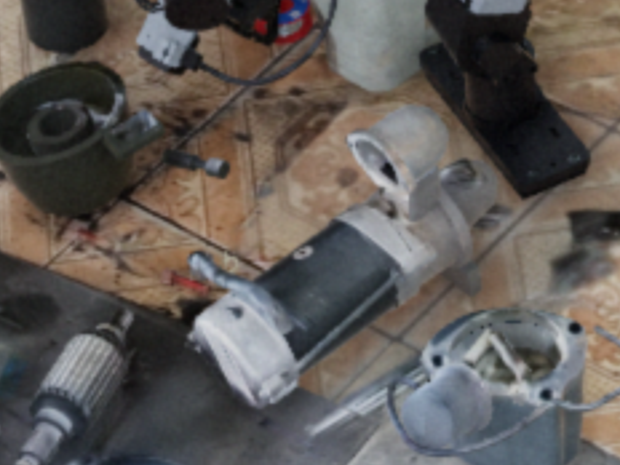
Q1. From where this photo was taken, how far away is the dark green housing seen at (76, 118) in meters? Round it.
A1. Approx. 3.6 metres

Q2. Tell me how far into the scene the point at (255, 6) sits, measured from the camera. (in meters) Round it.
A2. Approx. 3.6 metres

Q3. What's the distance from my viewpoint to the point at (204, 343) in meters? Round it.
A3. Approx. 3.4 metres

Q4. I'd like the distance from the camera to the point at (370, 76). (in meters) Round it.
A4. Approx. 3.6 metres

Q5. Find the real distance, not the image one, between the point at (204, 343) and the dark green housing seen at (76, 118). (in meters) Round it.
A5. Approx. 0.3 metres

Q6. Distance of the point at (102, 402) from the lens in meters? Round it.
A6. Approx. 3.4 metres

